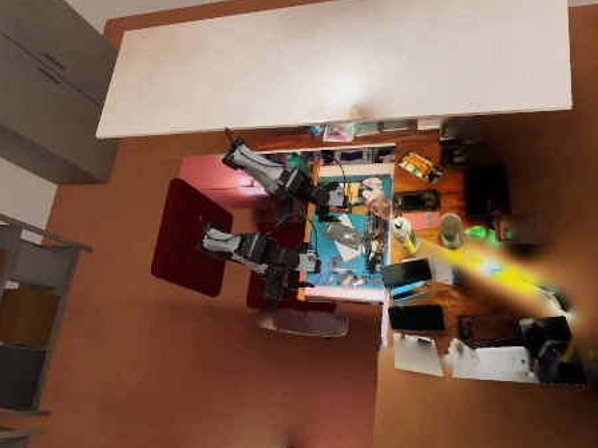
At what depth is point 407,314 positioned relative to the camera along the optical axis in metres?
1.596

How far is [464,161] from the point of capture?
5.519 ft

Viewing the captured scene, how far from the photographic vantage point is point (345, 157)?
2.282m

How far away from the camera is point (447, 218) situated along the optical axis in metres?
1.441

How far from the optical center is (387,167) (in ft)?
6.315

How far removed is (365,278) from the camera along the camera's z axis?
70.80 inches

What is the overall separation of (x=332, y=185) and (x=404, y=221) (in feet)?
1.088

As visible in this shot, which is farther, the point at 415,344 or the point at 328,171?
the point at 328,171

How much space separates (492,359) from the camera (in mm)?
1464

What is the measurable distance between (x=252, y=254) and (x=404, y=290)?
1.815 feet

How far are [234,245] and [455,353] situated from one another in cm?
77.9

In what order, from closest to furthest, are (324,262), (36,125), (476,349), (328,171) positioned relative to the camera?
1. (476,349)
2. (324,262)
3. (328,171)
4. (36,125)

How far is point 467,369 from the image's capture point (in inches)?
58.31

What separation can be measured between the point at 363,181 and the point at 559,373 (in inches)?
38.66

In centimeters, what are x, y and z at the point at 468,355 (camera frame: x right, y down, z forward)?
(54.1, 41.7, 149.3)

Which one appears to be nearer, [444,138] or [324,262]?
[444,138]

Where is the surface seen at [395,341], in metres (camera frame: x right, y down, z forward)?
(0.319, 0.388, 1.566)
